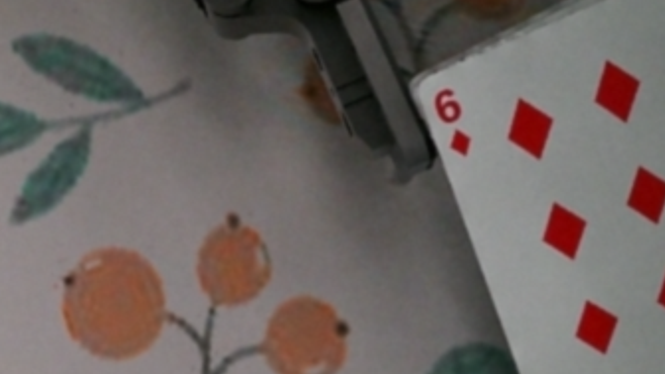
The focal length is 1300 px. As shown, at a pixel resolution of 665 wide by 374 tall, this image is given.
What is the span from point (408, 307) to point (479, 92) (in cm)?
7.5

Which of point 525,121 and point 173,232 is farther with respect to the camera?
point 173,232

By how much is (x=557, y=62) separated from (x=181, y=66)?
11.7 cm

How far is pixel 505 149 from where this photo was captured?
0.273m

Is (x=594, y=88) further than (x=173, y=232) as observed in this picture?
No

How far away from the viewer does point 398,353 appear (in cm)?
32.1

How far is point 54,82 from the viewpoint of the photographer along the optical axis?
350 millimetres

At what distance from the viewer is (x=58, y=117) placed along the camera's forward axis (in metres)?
0.347

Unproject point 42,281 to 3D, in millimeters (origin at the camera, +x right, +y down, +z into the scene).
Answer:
(-75, 25, 332)

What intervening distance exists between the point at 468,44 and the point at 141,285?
10.6 centimetres

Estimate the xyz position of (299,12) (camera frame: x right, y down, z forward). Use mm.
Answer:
(-7, -37, 280)

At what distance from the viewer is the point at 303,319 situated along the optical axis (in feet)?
1.066

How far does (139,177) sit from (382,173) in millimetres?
64

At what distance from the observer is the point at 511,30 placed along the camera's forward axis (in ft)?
0.889

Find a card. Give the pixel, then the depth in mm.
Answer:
(584,179), 279 mm

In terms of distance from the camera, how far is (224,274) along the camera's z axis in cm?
33.0

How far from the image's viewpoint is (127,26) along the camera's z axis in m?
0.354
